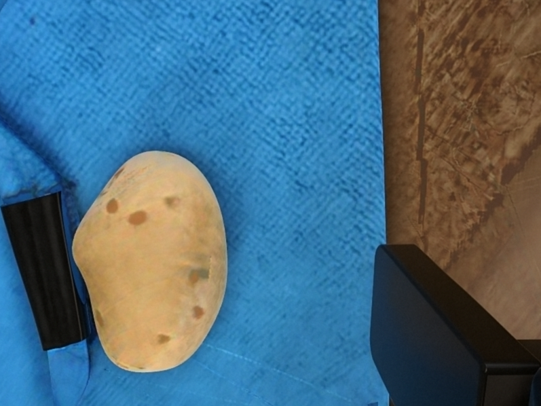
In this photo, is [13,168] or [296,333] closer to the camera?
[13,168]

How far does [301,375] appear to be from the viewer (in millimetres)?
157

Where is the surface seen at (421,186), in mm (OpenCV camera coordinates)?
(48, -5, 152)

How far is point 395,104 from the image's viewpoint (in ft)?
0.47

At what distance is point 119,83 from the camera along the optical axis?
131 mm

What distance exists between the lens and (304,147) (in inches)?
5.37

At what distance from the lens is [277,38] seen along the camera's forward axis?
129 millimetres

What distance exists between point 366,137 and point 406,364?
0.257 feet

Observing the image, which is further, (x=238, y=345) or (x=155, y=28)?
(x=238, y=345)

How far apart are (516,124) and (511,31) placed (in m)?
0.03

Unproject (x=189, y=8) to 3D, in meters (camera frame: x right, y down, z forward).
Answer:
(-0.023, -0.054, 0.128)

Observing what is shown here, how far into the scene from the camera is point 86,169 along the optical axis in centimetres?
13.7

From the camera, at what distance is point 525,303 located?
165 mm

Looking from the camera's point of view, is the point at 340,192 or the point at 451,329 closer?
the point at 451,329

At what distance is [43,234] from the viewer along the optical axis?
13.6cm

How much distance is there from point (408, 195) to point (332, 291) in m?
0.04

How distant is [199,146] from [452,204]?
8.3 centimetres
